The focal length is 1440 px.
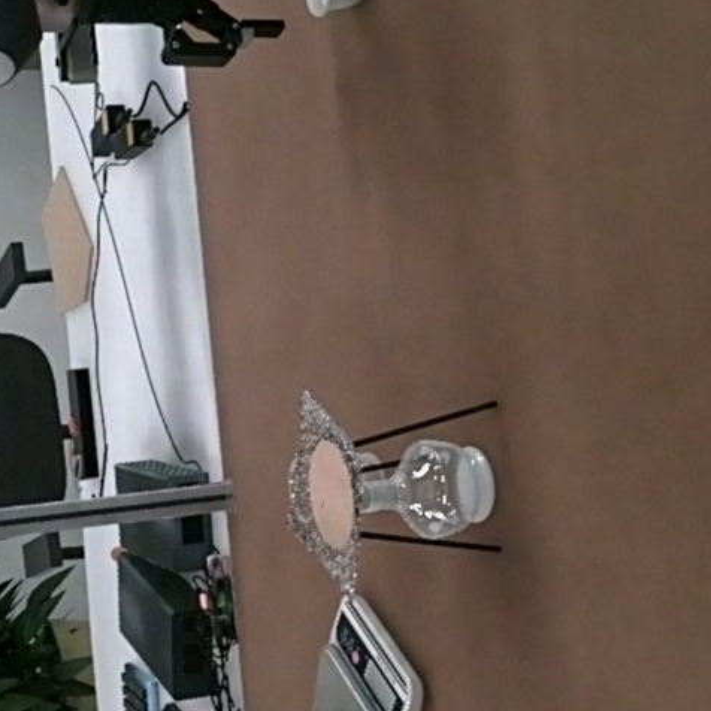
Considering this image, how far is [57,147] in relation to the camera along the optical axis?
232.8 cm

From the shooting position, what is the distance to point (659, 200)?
35.54 inches

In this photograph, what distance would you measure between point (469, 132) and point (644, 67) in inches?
8.71

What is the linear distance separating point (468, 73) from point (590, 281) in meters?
0.22

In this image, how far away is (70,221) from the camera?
2.25 m

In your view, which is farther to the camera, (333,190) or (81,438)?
(81,438)

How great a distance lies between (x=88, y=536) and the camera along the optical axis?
2.33m

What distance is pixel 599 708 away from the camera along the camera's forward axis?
1001mm

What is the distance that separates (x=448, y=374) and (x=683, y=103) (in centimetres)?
35.5

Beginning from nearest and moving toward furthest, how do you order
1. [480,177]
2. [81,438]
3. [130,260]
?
1. [480,177]
2. [130,260]
3. [81,438]

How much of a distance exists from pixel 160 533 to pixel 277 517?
0.910 ft

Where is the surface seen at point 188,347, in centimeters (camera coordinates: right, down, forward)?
(-20.7, -1.0, 178.1)

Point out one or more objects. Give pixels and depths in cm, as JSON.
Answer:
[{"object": "flat tan polygon", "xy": [79, 245], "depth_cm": 221.1}, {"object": "silver electronic scale", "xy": [390, 695], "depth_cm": 125.5}, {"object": "clear glass alcohol lamp", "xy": [420, 492], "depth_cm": 109.0}]

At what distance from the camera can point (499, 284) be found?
108.4 centimetres

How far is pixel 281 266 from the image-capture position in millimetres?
1476

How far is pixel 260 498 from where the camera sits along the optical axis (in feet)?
5.18

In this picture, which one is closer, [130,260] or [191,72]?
[191,72]

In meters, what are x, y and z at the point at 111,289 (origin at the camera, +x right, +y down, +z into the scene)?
(-0.356, -0.097, 2.093)
